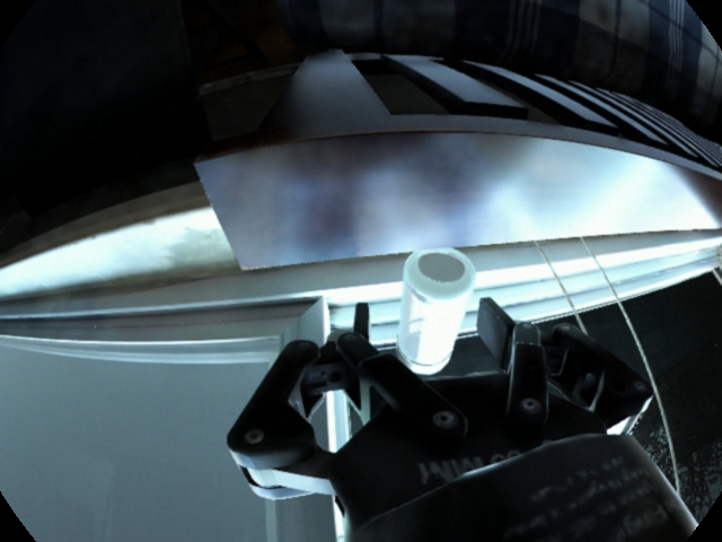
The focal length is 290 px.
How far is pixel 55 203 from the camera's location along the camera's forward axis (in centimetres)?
30.5

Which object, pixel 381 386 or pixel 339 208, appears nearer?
pixel 381 386

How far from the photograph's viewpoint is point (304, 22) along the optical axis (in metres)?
0.27

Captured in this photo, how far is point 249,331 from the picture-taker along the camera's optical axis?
198 millimetres

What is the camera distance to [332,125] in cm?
10.1

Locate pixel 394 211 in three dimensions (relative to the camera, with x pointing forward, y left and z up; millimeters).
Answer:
(122, -14, 25)

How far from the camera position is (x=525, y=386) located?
0.236ft

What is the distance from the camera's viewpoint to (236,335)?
195mm

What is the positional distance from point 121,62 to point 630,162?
19.02 inches

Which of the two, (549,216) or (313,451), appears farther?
(549,216)

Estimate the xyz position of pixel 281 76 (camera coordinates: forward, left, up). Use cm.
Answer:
(70.2, 23.4, 57.1)

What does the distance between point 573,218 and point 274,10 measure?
38.28 inches

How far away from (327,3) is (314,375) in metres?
0.37

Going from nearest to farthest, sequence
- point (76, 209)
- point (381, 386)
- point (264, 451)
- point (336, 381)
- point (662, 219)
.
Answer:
point (264, 451)
point (381, 386)
point (336, 381)
point (662, 219)
point (76, 209)

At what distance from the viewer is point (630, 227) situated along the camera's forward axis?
0.14 m

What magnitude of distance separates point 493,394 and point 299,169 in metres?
0.10

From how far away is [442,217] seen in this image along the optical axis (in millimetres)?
127
